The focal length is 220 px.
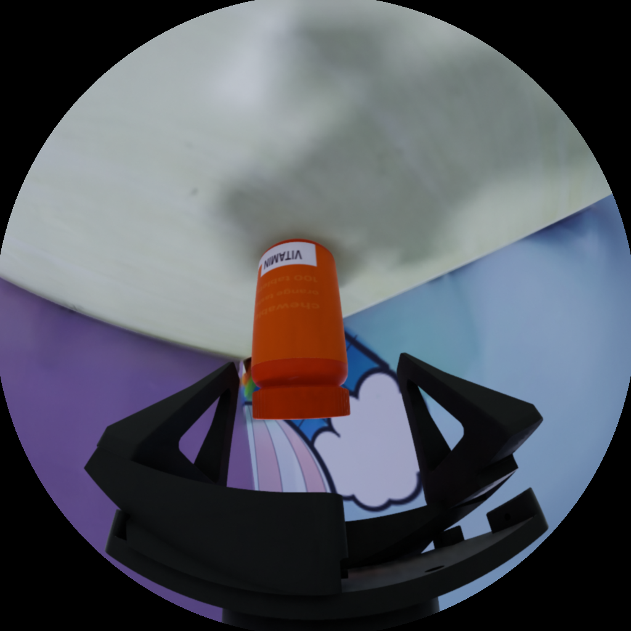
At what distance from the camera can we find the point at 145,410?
55 millimetres

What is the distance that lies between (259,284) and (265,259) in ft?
0.058

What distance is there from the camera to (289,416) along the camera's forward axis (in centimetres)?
8.6

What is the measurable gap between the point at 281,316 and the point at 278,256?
0.130 ft

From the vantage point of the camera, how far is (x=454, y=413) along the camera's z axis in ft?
0.200

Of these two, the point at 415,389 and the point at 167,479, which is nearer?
the point at 167,479

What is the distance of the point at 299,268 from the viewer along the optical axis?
0.387 ft

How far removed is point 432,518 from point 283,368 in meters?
0.091

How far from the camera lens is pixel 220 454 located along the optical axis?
0.081 m

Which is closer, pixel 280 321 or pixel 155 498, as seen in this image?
pixel 155 498

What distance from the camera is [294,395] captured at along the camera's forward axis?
90 millimetres

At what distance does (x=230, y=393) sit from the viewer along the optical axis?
0.334ft

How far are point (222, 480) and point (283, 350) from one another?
0.230 feet

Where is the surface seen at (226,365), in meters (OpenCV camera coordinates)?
(-0.045, 0.025, 0.104)

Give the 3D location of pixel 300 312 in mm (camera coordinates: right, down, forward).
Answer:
(-7, -2, 106)

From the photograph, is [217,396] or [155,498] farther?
[217,396]

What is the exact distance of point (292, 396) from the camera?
0.293ft

